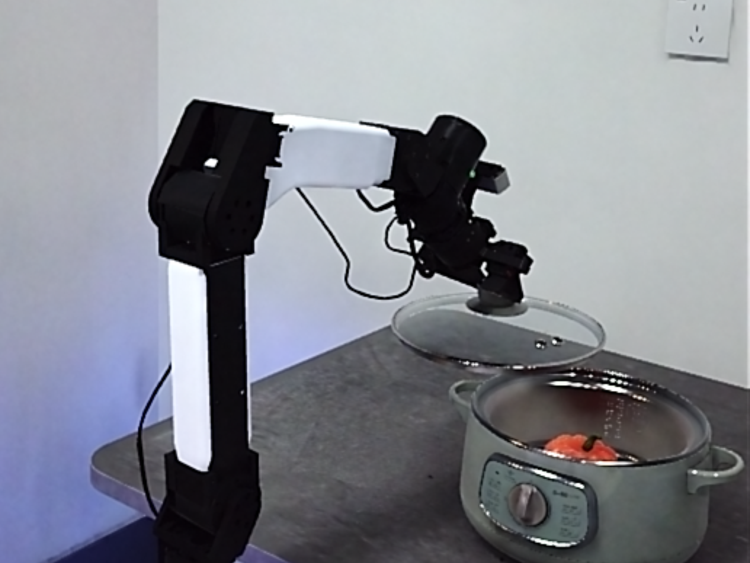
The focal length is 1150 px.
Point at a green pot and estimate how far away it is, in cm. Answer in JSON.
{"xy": [656, 499], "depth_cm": 107.1}
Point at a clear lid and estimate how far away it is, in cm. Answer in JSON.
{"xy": [496, 328], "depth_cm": 123.1}
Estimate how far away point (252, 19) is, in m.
2.094
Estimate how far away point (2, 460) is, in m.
2.117
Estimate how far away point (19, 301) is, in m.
2.094
